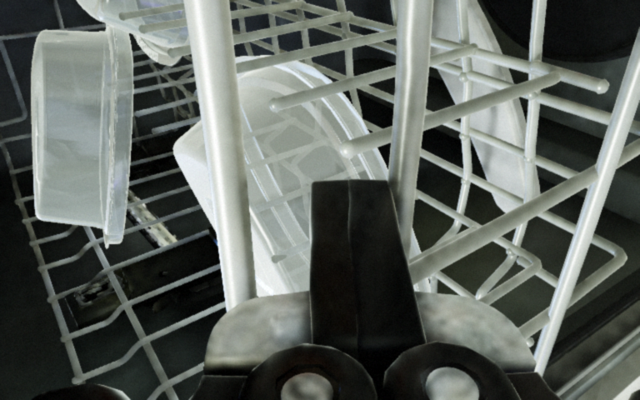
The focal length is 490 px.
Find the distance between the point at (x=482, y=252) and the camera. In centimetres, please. 45.7 centimetres
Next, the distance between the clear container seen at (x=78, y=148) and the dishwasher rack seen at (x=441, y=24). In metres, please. 0.246 metres
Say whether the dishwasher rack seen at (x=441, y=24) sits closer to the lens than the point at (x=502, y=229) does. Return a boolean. False
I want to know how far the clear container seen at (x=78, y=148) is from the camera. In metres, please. 0.333 metres
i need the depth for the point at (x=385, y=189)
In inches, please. 3.1 inches
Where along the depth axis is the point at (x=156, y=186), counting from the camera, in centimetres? 55.7 centimetres
